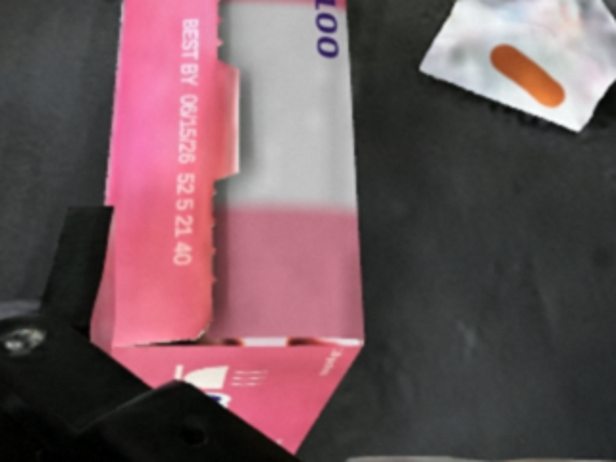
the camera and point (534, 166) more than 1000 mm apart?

No.

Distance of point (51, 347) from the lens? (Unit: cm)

It's 11.0 cm away.

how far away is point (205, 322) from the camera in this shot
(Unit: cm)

Approximately 23.2 cm.

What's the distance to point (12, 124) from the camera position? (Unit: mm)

Roughly 421 mm from the viewpoint.

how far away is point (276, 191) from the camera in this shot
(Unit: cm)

The camera is 25.5 cm from point (276, 191).

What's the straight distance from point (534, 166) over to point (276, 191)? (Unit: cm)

Around 23.1 cm, point to point.

